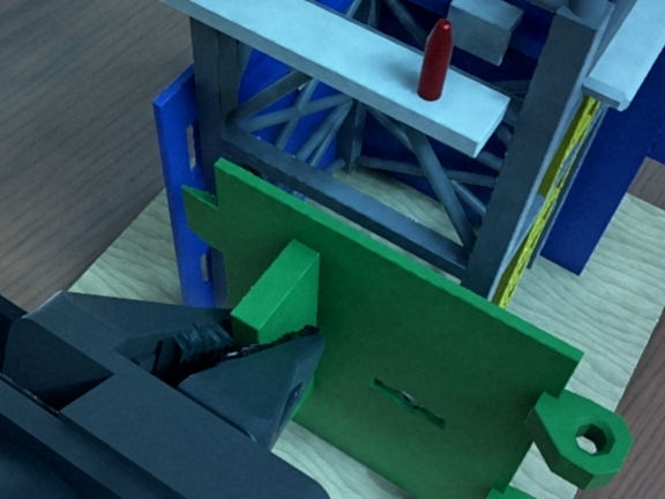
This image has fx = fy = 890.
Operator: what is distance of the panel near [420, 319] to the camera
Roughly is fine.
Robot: 0.21 meters
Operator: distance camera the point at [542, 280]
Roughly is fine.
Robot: 0.34 meters
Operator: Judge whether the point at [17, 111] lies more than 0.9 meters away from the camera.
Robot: Nope
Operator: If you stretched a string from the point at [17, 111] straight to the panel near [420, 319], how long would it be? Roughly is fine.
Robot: 0.26 meters
